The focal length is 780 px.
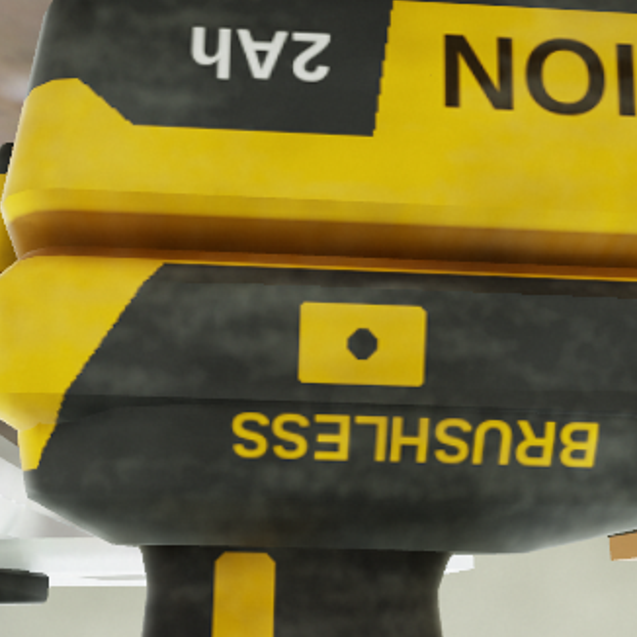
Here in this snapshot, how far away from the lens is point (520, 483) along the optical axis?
0.08 metres

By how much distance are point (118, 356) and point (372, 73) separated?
0.04 meters

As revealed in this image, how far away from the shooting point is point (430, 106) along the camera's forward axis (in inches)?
3.42

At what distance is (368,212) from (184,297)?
0.070 feet

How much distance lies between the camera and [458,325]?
0.08 metres

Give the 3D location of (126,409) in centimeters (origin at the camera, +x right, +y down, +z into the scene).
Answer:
(-2.0, 1.0, 8.2)

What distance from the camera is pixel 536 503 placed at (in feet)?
0.28

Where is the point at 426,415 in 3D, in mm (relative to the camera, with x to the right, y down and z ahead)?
(12, 10, 83)

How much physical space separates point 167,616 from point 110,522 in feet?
0.05

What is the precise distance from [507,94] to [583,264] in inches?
0.80

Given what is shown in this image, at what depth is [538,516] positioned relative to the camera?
0.09 metres

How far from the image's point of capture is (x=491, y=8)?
91 millimetres

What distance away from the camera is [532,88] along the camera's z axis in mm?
88

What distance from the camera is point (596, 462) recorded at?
85 mm
